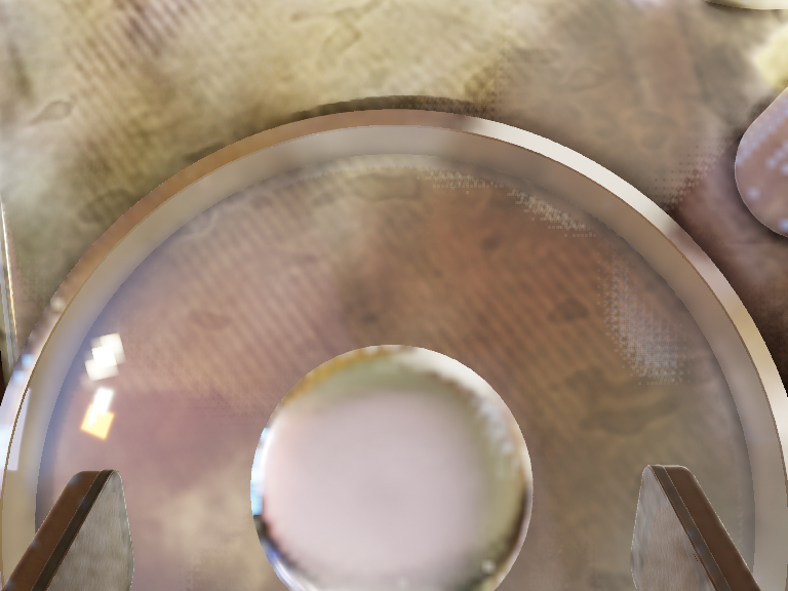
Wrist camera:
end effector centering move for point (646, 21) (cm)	7 right; 6 up
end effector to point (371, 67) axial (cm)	11
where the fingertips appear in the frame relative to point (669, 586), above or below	above
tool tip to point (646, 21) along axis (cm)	12
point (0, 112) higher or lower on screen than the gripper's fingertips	higher
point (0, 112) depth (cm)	21
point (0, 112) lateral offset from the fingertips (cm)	10 left
